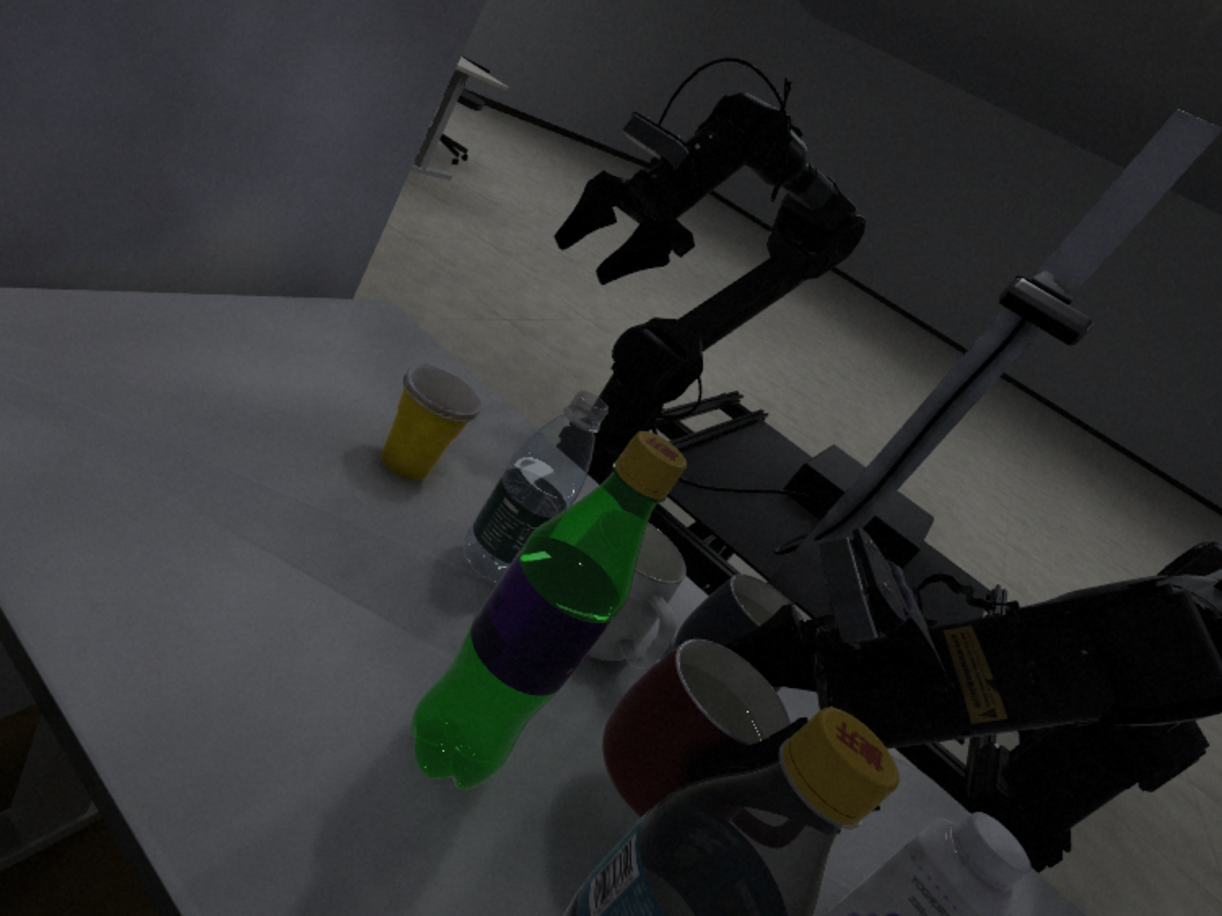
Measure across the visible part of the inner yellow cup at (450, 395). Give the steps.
Physical span ≈ 7.2 cm
Endpoints: (406, 373), (479, 409)
Span in the image = √((479 - 406)² + (409 - 373)²) = 81 px
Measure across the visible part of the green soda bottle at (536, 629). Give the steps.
Physical span ≈ 5.9 cm
Endpoints: (489, 596), (580, 660)
Span in the image = √((580 - 489)² + (660 - 596)²) = 111 px
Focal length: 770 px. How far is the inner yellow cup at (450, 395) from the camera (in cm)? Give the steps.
Depth = focal length × physical span / span in the image = 770 × 7.2 / 81 = 68.4 cm
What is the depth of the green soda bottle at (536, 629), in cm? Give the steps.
Depth = focal length × physical span / span in the image = 770 × 5.9 / 111 = 40.9 cm
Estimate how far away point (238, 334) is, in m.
0.771
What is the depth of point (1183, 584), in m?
0.406
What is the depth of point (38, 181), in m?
0.645
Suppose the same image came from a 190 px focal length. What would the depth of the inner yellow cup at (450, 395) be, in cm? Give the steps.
Depth = focal length × physical span / span in the image = 190 × 7.2 / 81 = 16.9 cm
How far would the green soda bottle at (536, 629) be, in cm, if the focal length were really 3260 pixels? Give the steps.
Depth = focal length × physical span / span in the image = 3260 × 5.9 / 111 = 173.3 cm
